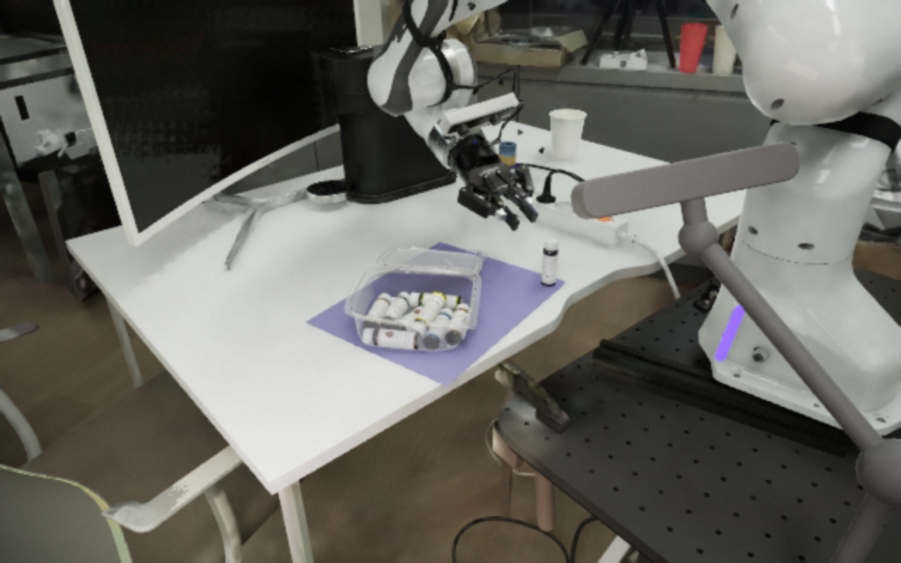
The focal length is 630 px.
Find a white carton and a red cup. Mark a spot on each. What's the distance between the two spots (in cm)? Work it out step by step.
White carton: pixel (624, 61), depth ≈ 217.0 cm
Red cup: pixel (696, 40), depth ≈ 206.8 cm
Gap across the image ≈ 20.9 cm
Depth gap = 217.0 - 206.8 = 10.2 cm
Distance = √(gap across the image² + depth gap²) = √(20.9² + 10.2²) = 23.3 cm
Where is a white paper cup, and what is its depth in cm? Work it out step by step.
Location: (563, 123)
Opposite edges: (568, 109), (568, 161)
Size in pixels = 161 - 109 = 52 px
True size ≈ 13.2 cm
Distance from the camera = focal length · true size / size in pixels = 630 · 13.2 / 52 = 159.9 cm
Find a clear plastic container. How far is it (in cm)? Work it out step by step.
Location: (401, 272)
Opposite edges: (347, 295), (480, 301)
Size in pixels = √((480 - 347)² + (301 - 295)²) = 133 px
True size ≈ 18.3 cm
Distance from the camera = focal length · true size / size in pixels = 630 · 18.3 / 133 = 86.7 cm
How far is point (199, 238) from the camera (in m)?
1.192
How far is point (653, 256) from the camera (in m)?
1.104
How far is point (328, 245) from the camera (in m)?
1.159
